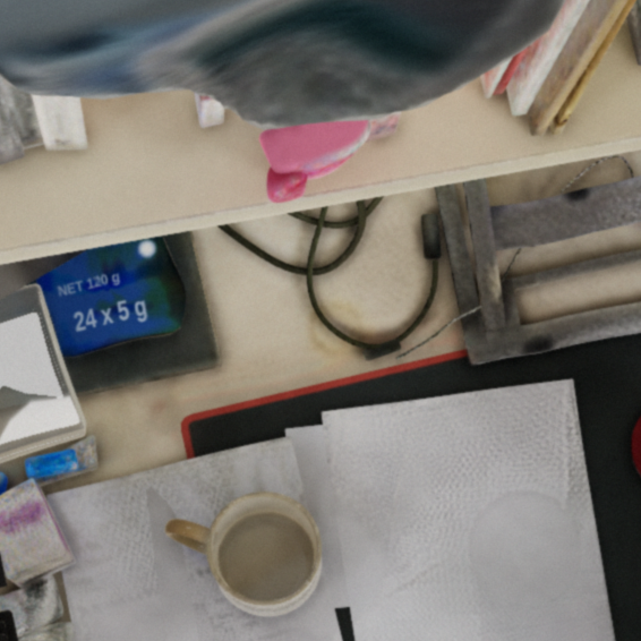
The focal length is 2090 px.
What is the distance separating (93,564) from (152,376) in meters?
0.165

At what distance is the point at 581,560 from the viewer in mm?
1724

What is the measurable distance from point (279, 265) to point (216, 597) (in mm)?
290

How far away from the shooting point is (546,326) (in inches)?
69.85

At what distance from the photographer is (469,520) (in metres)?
1.733

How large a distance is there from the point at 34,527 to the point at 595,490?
1.522ft

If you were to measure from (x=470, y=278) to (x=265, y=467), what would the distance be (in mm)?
238

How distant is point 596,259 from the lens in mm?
1789

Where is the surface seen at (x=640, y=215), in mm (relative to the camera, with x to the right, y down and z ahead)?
(270, -88, 1765)

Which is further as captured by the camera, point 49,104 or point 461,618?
point 461,618

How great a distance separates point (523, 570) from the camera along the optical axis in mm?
1721

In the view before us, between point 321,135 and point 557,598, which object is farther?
point 557,598

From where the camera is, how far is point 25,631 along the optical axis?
170.4 cm

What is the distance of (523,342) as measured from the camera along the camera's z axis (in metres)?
1.769

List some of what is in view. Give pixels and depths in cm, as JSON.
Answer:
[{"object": "book", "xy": [541, 117], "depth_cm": 127.3}, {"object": "patterned ceramic cup", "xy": [282, 574], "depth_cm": 171.5}, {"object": "grey metal laptop stand", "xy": [573, 218], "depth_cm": 176.4}]

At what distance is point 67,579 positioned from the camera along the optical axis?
1.723 metres

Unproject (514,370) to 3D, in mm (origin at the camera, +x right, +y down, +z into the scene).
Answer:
(164, 43, 1772)
